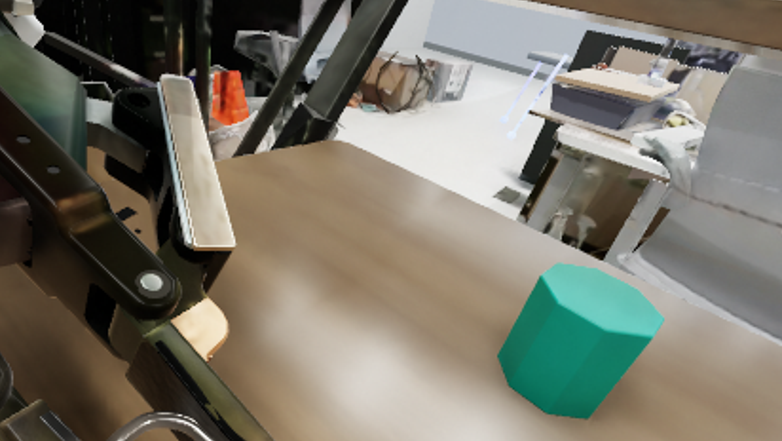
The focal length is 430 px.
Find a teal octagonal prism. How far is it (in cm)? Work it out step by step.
Position in the image: (549, 350)
Opposite edges: (527, 400), (616, 279)
Span in pixels = sqrt((616 - 527)^2 + (400 - 279)^2) = 150 px
Actual span ≈ 5.2 cm
Distance from the camera = focal length * actual span / span in pixels = 430 * 5.2 / 150 = 14.9 cm
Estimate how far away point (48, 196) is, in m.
0.084
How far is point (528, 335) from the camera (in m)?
0.151
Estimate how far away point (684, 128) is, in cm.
93.6
